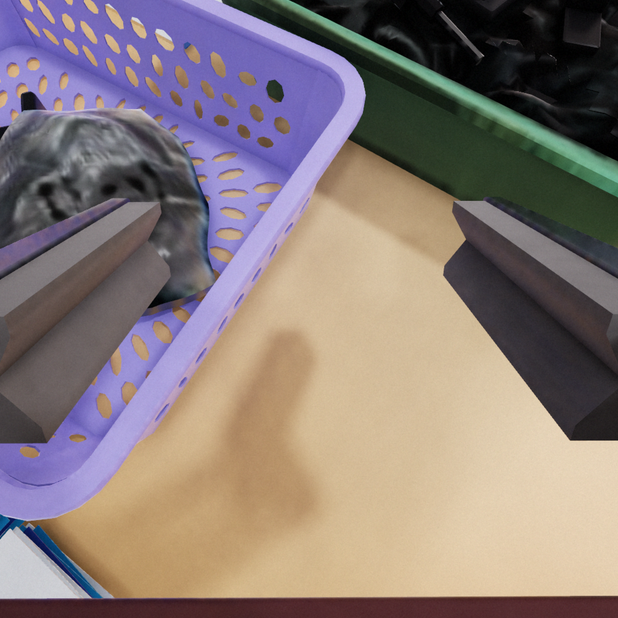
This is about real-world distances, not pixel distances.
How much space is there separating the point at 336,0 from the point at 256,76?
4.6 cm

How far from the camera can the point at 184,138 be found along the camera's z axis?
8.95 inches

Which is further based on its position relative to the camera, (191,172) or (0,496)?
(191,172)

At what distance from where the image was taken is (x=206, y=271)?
193mm

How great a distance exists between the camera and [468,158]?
0.18m

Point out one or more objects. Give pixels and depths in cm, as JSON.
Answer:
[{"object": "purple plastic basket", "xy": [41, 489], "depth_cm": 11.4}]

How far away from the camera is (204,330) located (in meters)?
0.13

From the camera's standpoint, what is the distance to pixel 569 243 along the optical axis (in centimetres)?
7.3

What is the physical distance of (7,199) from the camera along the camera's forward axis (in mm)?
169

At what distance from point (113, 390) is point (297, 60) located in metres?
0.15

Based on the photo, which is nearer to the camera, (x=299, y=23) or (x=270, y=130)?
(x=299, y=23)

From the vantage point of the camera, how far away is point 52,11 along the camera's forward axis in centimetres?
21.9

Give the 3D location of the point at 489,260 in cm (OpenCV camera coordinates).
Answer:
(3.9, -1.0, 9.6)

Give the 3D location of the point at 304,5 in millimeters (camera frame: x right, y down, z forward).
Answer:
(-2, -128, 185)

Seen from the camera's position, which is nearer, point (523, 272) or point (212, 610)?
point (212, 610)

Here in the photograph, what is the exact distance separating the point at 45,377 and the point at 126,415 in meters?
0.06

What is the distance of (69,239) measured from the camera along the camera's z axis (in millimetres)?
78

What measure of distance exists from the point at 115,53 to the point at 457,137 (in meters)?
0.17
